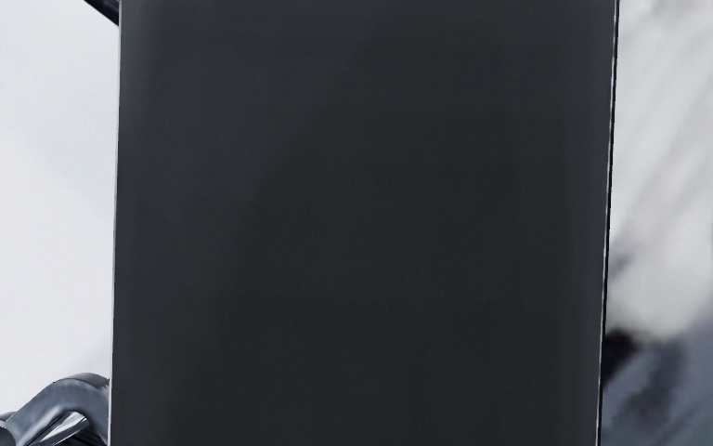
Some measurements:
lens-to-point (50, 394) distance:
409 mm
point (641, 411) depth from viewpoint:
217 mm
lens-to-point (536, 327) distance:
46 mm
